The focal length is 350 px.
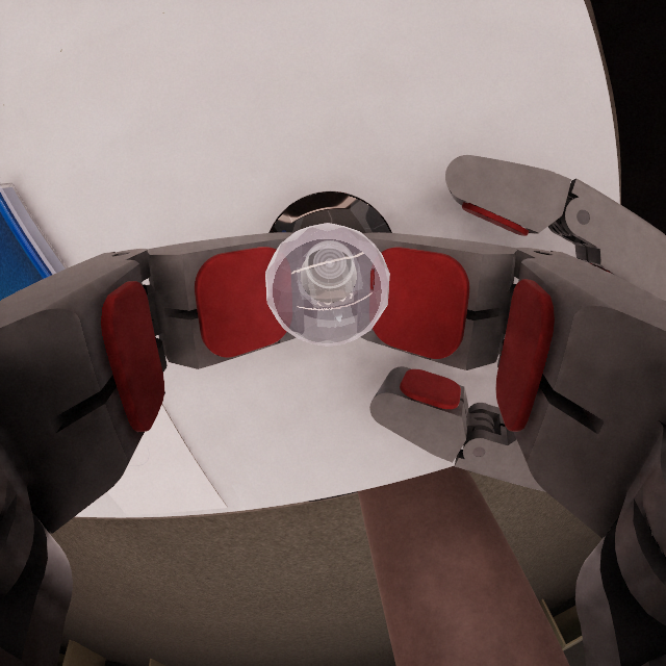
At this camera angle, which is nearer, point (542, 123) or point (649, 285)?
point (649, 285)

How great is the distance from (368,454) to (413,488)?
0.163m

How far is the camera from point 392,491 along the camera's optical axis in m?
0.368

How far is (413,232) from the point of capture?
0.582 ft

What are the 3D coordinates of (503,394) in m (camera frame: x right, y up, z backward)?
(0.039, -0.014, -0.072)

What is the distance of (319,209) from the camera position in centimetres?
12.4

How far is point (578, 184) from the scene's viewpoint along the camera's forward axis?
10.2 centimetres

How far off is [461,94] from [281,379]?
19.5 centimetres

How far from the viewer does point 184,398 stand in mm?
202

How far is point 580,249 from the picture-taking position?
131 mm

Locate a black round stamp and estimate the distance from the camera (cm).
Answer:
(342, 265), 8.4 cm

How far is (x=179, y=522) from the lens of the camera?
3.614ft

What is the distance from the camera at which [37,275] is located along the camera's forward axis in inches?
5.79

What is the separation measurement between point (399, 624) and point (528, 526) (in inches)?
66.11

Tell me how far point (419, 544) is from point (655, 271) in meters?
0.309

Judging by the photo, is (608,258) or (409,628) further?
(409,628)

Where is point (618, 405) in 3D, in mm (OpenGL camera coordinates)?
(43, -11, -39)

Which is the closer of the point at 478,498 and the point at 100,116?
the point at 100,116
